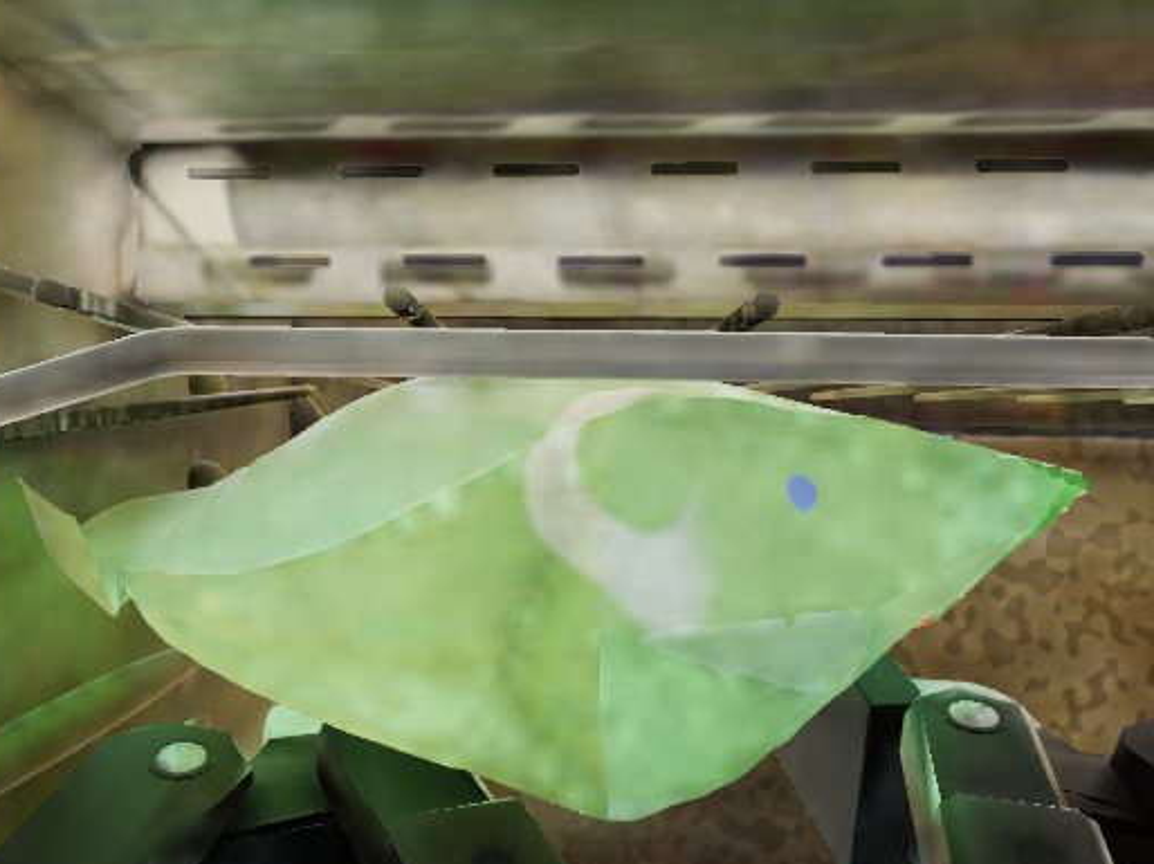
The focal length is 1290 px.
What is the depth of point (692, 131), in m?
0.15
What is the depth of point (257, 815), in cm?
11.7
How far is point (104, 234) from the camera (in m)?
0.16
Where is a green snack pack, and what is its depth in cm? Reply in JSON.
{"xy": [497, 564], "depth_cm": 10.9}
